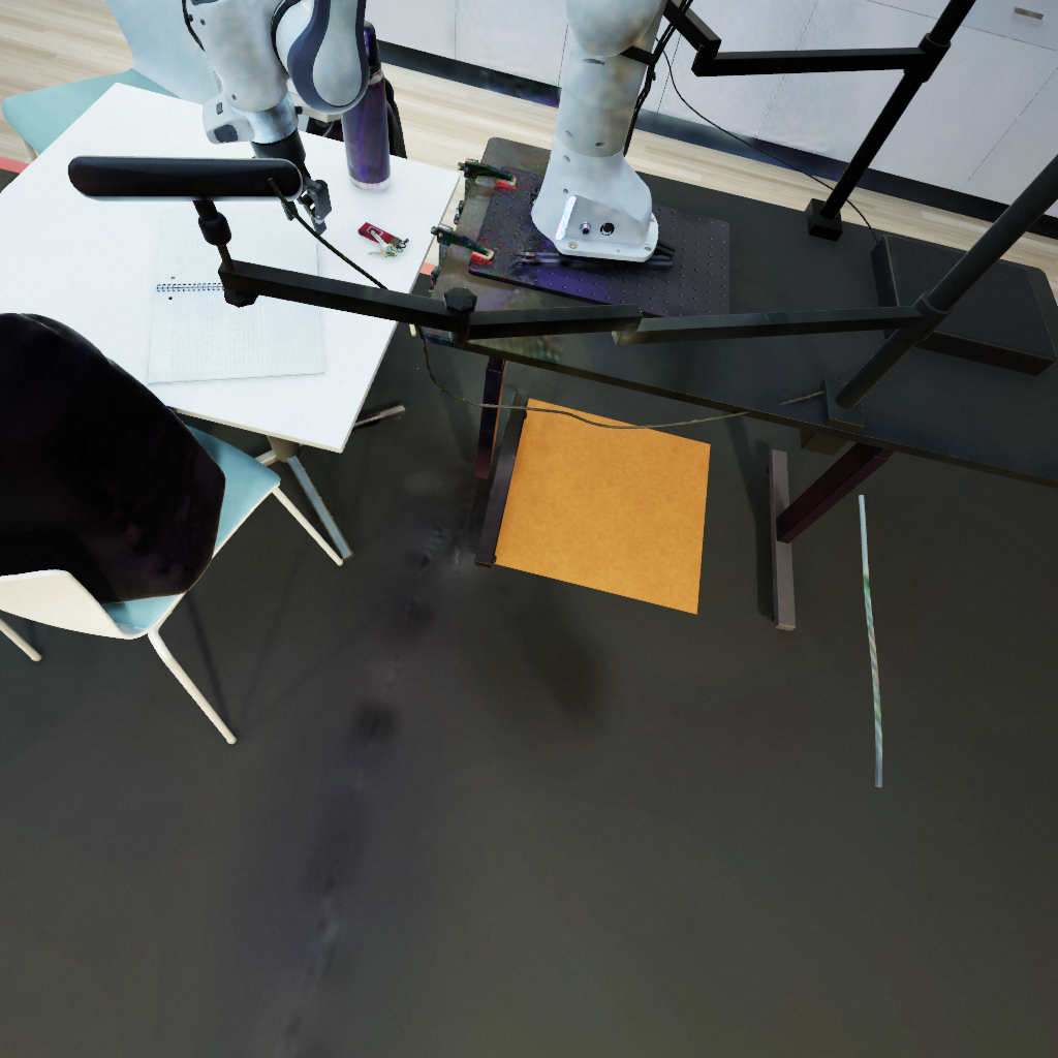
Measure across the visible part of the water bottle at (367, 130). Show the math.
Physical span ≈ 8.5 cm
Opposite edges: (343, 132), (388, 129)
Apparent span = √((388 - 343)² + (132 - 129)²) = 45 px
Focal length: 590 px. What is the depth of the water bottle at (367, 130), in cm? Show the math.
Distance from the camera = focal length · physical span / apparent span = 590 · 8.5 / 45 = 111.4 cm
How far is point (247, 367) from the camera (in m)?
0.974
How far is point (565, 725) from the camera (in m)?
1.495
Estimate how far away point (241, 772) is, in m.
1.353
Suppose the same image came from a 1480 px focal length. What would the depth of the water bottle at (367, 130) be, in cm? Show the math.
Distance from the camera = focal length · physical span / apparent span = 1480 · 8.5 / 45 = 279.6 cm
